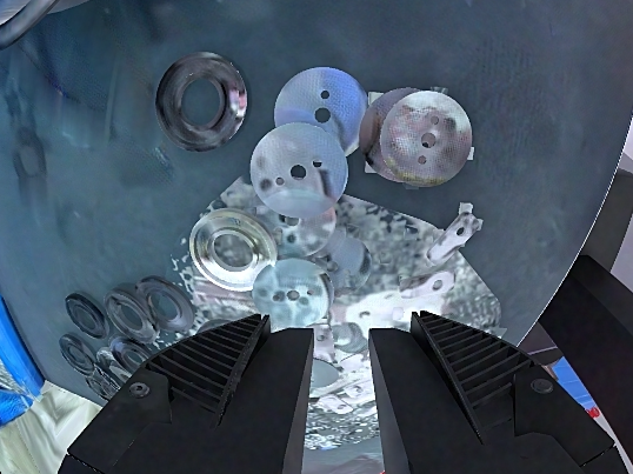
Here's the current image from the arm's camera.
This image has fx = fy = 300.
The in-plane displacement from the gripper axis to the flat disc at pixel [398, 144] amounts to 25 millimeters right and 72 millimeters up.
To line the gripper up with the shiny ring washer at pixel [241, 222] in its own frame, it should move 48 millimeters left and 36 millimeters up.
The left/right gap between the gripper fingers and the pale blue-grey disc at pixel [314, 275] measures 13 millimeters left.
